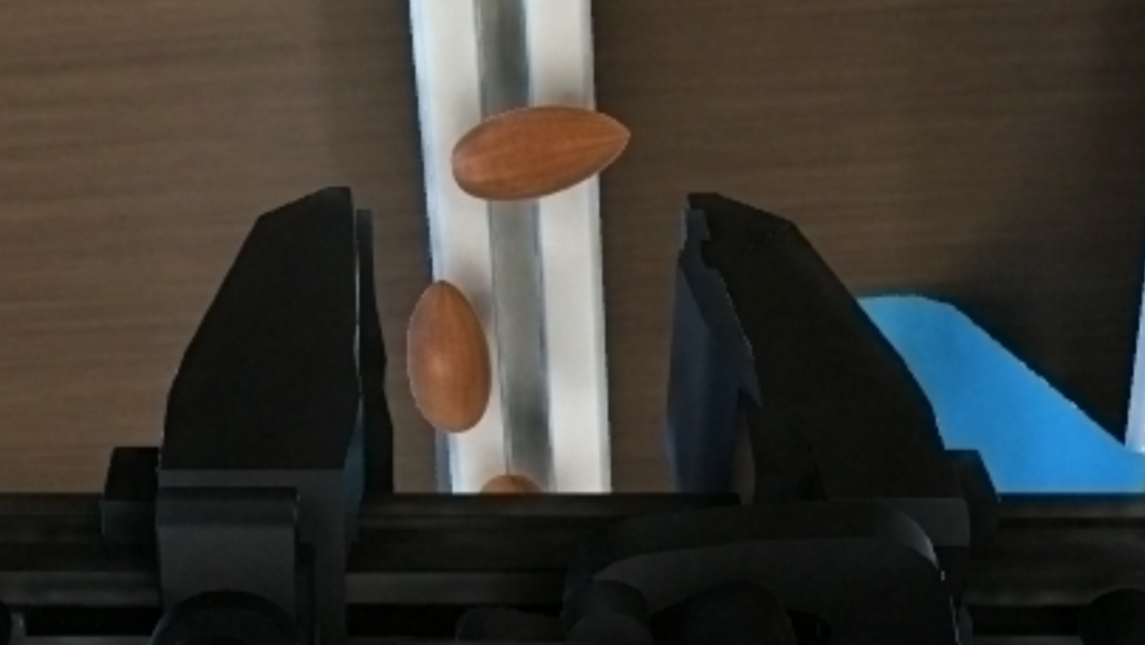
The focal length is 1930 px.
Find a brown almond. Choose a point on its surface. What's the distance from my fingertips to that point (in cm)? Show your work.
Where the fingertips would meet: at (521, 302), depth ~ 19.1 cm
Brown almond: at (521, 165), depth ~ 21.1 cm
Ahead = object depth - fingertip depth = 21.1 - 19.1 = 2.0 cm
Right of the fingertips ~ 0.1 cm
Down from the fingertips ~ -1.3 cm
Total distance = sqrt(ahead**2 + right**2 + down**2) = sqrt(2.0**2 + 0.1**2 + (-1.3)**2) = 2.4 cm
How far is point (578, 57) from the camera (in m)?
0.213
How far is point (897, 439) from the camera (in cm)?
15.1
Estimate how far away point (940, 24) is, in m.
0.235
